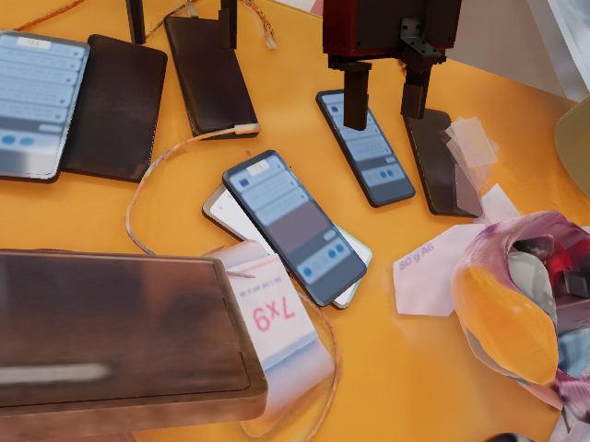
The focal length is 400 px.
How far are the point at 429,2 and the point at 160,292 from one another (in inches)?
14.17

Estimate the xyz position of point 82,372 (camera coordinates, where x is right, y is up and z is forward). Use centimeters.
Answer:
(-8.4, -6.0, 16.0)

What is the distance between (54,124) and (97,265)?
166mm

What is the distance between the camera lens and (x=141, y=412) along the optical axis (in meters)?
0.15

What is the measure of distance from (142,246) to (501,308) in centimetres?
29.6

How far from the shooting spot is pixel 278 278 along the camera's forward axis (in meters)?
0.36

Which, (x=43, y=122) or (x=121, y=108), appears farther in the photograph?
(x=121, y=108)

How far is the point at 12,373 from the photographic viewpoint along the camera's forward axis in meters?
0.15

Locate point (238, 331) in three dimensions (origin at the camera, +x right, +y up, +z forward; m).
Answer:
(-0.030, -0.058, 0.210)

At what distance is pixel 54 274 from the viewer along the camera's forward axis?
24.1cm

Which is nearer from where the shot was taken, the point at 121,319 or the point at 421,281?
the point at 121,319

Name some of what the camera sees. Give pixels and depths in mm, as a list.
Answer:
- lit phone (374, 178): 469 mm
- dark phone (121, 113): 389 mm

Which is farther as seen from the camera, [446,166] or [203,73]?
[446,166]

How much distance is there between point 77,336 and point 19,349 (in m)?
0.02

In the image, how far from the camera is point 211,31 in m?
0.48

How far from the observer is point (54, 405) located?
0.463ft

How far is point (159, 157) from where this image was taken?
38.2cm

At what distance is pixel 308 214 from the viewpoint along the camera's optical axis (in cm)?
40.4
